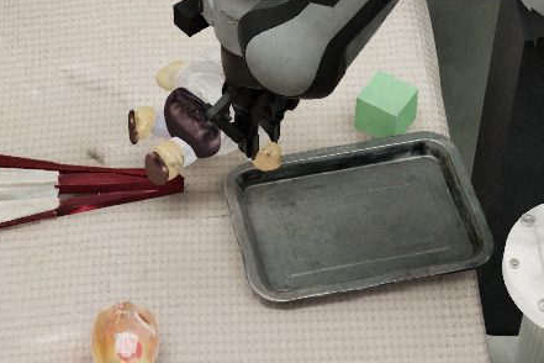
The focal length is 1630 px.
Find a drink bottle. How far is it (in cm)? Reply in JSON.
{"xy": [126, 332], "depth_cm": 155.4}
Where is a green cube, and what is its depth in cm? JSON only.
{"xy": [391, 115], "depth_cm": 175.1}
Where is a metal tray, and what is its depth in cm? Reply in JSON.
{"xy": [427, 190], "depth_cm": 173.7}
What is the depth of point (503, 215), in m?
2.127
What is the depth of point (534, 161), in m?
2.046
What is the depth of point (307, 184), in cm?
175.0
